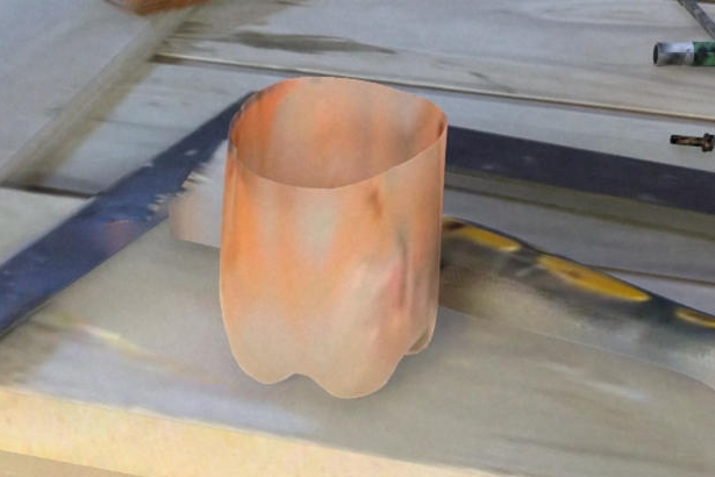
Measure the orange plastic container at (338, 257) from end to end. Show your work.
Physical size ≈ 13.1 cm
Edge pixels: (323, 388), (339, 78)
Apparent size = sqrt((339 - 323)^2 + (388 - 78)^2) = 310 px
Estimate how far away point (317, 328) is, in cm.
51.0
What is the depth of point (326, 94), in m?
0.551
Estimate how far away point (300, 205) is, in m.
0.477
